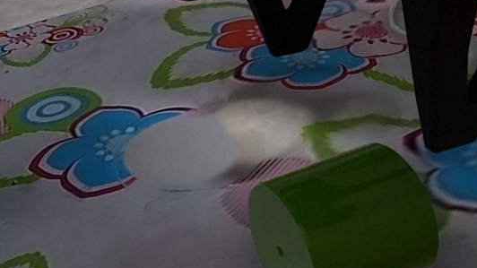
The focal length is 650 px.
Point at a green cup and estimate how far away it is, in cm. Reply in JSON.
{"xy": [337, 221], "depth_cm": 20.8}
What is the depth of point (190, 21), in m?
0.476
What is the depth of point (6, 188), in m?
0.335
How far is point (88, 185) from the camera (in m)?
0.326
